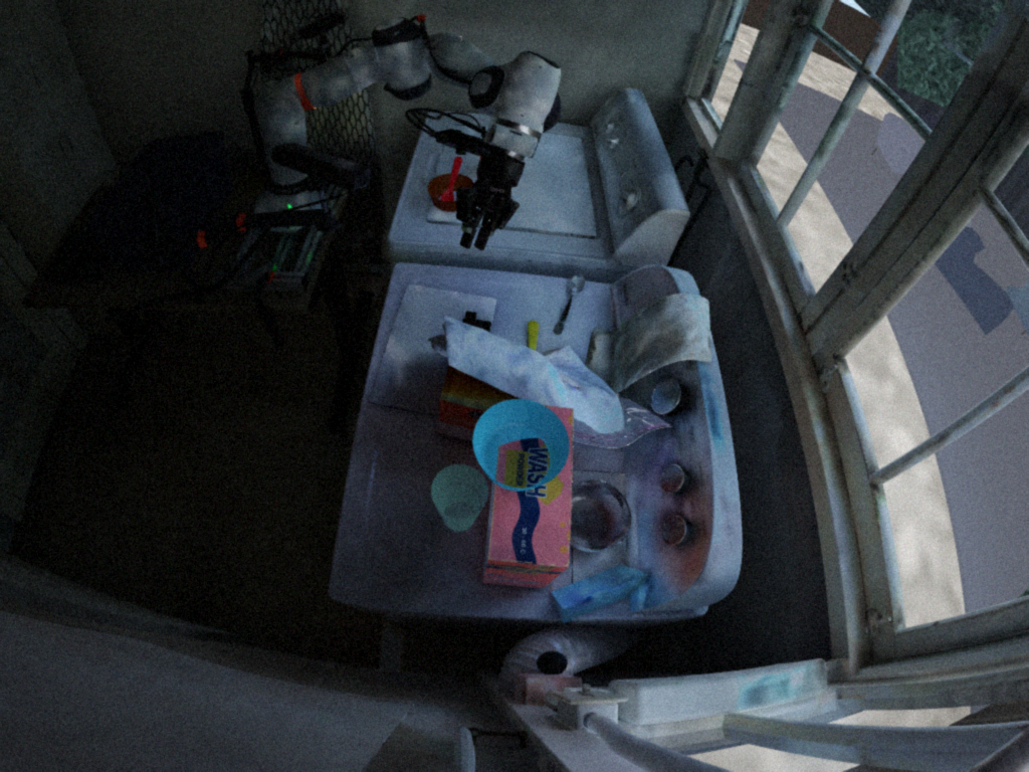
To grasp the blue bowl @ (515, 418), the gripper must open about 11.8 centimetres.
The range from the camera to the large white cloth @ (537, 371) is 78.9 centimetres.
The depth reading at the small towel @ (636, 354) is 90.8 centimetres.
